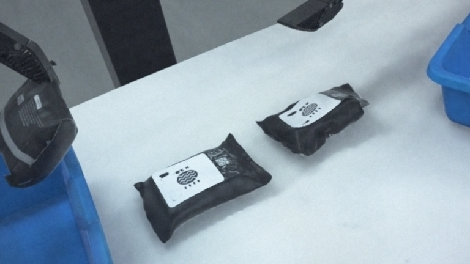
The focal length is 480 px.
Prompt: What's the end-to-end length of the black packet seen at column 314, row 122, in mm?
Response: 120 mm

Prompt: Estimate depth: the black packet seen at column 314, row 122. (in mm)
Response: 544 mm

